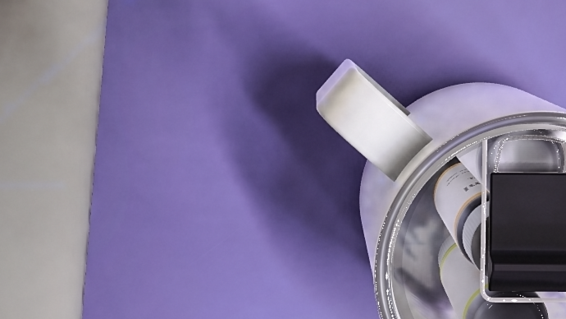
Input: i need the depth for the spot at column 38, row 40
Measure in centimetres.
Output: 35.8 centimetres
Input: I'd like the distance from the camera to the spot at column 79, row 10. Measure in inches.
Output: 14.0 inches
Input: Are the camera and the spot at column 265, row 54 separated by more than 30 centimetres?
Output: Yes
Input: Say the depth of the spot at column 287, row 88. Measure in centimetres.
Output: 35.5 centimetres
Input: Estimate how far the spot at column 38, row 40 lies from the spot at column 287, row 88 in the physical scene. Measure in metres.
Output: 0.091 metres
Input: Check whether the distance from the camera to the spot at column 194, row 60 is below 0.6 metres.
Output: Yes
